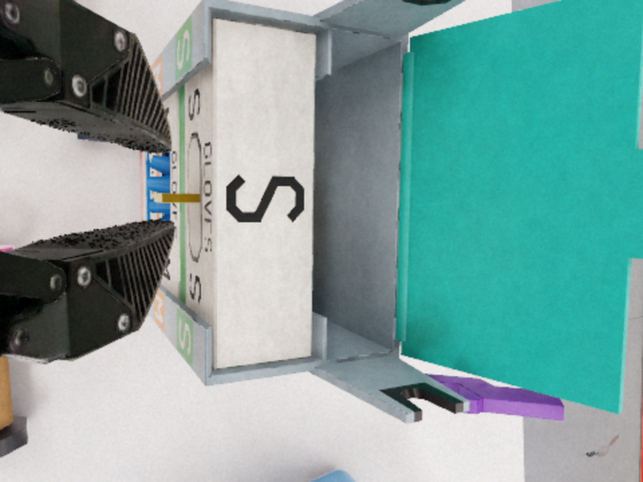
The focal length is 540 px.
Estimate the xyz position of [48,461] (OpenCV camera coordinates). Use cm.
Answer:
(-20.9, 16.9, 41.3)

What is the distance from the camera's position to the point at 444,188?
229 mm

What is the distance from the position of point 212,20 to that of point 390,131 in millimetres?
92

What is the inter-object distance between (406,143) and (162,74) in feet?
0.437

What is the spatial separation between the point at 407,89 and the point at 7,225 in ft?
1.017

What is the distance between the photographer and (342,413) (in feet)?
1.732

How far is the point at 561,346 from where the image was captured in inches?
7.72

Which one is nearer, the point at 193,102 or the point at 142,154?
the point at 193,102

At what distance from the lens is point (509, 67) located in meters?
0.205

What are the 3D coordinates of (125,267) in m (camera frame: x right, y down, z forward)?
(-0.056, 0.007, 0.153)

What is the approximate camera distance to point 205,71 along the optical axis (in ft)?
0.720

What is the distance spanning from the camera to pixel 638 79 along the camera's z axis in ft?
0.573

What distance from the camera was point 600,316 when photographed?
0.186 metres

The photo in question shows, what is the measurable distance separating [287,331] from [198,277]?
0.046 metres

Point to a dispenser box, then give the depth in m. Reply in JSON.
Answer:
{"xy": [513, 243], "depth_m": 0.207}

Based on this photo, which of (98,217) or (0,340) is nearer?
(0,340)

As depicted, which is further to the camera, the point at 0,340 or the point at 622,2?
the point at 622,2

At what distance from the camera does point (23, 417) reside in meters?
0.390
